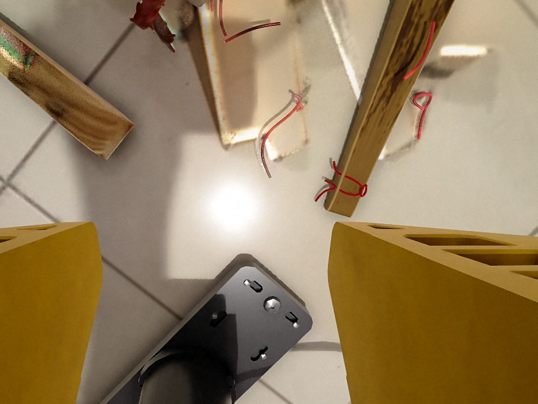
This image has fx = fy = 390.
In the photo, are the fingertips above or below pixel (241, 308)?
above

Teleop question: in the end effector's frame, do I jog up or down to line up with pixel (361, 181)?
down

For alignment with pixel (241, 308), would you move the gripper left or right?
right

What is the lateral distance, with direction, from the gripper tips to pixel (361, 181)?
right by 93 mm

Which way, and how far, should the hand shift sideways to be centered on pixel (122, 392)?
left by 71 mm

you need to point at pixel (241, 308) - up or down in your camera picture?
down

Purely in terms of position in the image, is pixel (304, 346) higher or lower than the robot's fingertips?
lower

